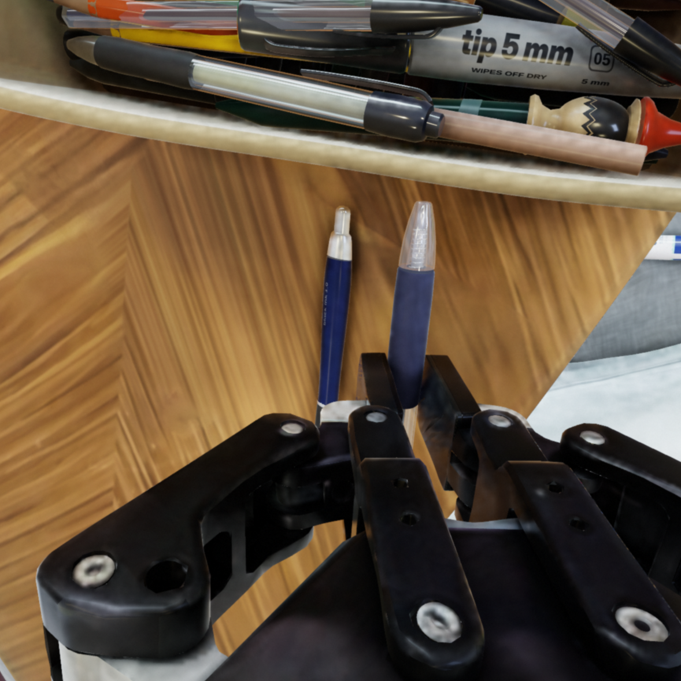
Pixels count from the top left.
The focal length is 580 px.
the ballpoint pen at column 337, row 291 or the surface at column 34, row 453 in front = ballpoint pen at column 337, row 291
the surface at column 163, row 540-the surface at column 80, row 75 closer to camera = surface at column 163, row 540
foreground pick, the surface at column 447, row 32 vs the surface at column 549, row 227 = surface at column 447, row 32
